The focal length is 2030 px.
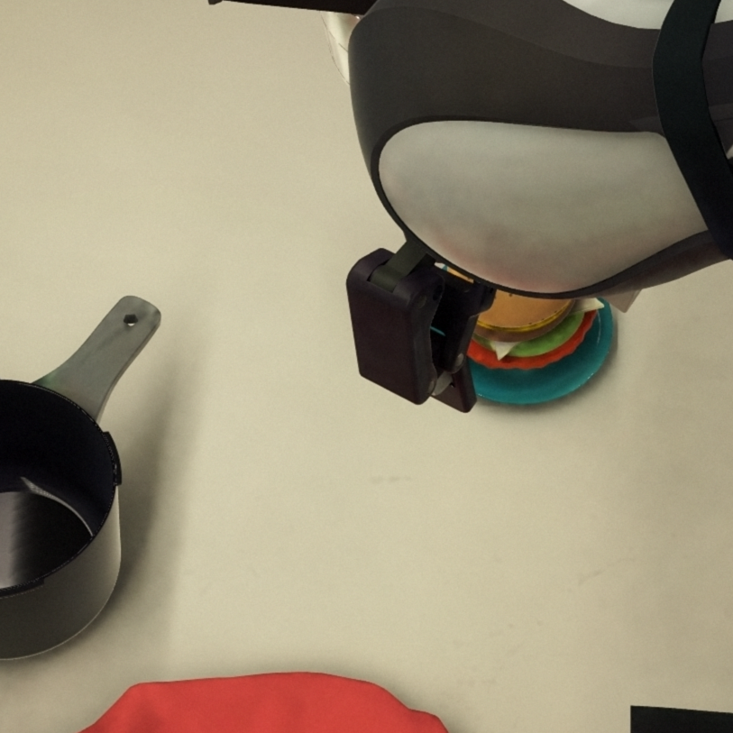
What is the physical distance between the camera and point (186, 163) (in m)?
1.120

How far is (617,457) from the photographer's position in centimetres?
102.3

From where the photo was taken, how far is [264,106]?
3.750 ft

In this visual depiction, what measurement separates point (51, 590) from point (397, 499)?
19.2 cm

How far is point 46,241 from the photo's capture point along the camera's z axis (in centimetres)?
109.0

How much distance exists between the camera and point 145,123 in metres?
1.135

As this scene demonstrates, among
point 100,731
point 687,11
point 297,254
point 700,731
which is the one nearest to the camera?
point 687,11

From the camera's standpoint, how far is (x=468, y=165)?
47.6 centimetres

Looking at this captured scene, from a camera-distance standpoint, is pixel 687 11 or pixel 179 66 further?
pixel 179 66

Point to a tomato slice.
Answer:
[540, 360]

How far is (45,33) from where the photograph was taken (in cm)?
117.0

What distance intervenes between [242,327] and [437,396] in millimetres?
299

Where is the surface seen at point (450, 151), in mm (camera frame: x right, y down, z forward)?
(20, -50, 476)

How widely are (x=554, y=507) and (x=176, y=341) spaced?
0.215 m

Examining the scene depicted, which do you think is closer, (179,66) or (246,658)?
(246,658)

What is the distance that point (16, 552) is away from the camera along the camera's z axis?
38.82 inches

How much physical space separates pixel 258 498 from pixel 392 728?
0.150 meters

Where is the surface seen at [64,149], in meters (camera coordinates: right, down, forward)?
(-0.167, -0.120, 1.124)
